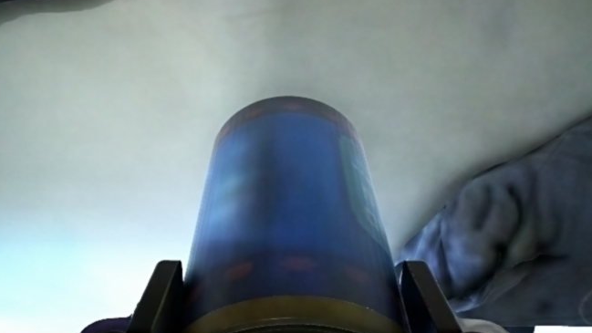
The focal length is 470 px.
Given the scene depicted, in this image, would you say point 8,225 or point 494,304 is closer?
point 494,304

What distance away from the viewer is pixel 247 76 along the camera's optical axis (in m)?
0.251

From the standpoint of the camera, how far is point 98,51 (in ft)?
0.791

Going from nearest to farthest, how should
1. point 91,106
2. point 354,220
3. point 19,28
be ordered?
point 354,220
point 19,28
point 91,106

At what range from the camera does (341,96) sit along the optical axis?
259 millimetres

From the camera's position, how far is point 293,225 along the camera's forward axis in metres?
0.137

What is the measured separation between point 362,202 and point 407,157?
13.1 cm

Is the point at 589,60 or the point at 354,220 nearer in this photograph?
the point at 354,220

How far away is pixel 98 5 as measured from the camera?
0.227m

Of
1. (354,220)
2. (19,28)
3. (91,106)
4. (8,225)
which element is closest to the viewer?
(354,220)

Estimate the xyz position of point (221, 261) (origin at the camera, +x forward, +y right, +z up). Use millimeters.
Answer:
(133, -21, -27)

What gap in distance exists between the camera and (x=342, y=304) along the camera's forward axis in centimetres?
11.6

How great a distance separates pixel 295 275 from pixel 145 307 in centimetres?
3.9

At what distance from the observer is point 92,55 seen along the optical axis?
242 mm

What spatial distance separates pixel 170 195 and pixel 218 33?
0.114 metres

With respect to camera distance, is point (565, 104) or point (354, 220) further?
point (565, 104)

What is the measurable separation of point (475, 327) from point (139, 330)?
0.082 m

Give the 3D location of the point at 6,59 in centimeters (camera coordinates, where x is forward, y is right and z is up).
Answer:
(24.3, -15.1, 5.6)

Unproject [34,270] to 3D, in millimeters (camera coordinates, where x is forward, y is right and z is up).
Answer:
(340, -190, -76)

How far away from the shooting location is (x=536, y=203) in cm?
25.8

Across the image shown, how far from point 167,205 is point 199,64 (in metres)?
0.103

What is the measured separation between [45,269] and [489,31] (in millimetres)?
328

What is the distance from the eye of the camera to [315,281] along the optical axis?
0.396ft
